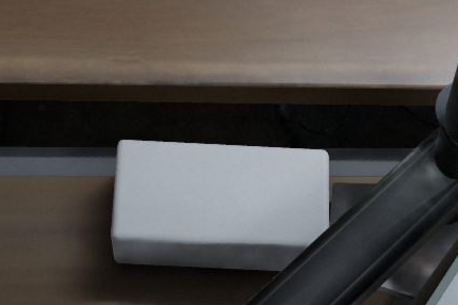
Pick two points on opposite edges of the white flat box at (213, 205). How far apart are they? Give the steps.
Real span ~ 14.2 cm
Edges: (112, 201), (328, 211)
Span in pixels = sqrt((328 - 112)**2 + (211 - 201)**2) = 216 px
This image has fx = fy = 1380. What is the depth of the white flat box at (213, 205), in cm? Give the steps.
Depth = focal length * real span / span in pixels = 1380 * 14.2 / 216 = 90.7 cm
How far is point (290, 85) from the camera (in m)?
0.941
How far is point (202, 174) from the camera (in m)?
0.915
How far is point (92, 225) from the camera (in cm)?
94.5
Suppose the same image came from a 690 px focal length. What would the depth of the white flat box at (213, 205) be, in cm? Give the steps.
Depth = focal length * real span / span in pixels = 690 * 14.2 / 216 = 45.4 cm
